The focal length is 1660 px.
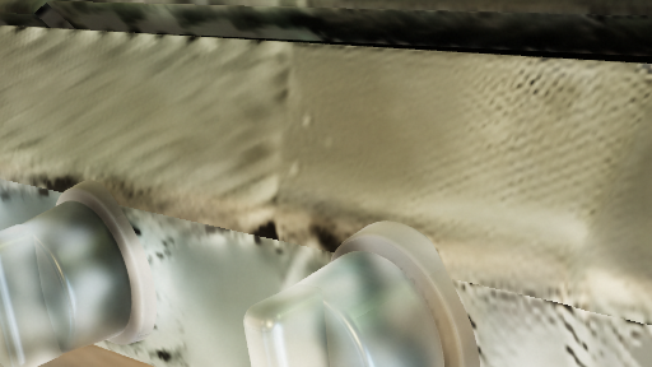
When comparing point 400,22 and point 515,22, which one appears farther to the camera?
point 400,22

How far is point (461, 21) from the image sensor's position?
1.350ft

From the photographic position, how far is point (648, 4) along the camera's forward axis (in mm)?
360

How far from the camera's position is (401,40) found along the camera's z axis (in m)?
0.442

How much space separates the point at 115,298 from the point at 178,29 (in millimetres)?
99

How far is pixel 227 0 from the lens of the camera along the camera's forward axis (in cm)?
48.8

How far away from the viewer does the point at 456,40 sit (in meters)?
0.423

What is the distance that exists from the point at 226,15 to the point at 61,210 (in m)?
0.076

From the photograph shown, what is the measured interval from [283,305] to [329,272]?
1.7 centimetres

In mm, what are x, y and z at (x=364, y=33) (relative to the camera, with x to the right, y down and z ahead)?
(11, -41, 451)

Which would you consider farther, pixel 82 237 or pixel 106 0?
pixel 106 0

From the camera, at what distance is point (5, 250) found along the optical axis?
46.8 centimetres

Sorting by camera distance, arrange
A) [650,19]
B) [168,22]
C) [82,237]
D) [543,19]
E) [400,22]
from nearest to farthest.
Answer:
[650,19], [543,19], [400,22], [82,237], [168,22]

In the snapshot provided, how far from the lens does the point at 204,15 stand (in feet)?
1.658

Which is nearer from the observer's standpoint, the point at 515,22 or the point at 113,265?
the point at 515,22

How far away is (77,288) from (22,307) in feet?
0.059

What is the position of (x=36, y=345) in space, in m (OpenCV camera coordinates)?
(-0.083, 0.047, 0.477)

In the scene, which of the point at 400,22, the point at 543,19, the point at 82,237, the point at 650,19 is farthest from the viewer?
the point at 82,237

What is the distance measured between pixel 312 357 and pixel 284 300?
1.4 cm

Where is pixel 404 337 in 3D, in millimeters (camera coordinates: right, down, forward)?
(17, 33, 359)

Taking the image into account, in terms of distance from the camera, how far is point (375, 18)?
0.438m

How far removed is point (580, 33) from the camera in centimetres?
38.4

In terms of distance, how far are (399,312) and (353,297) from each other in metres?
0.010
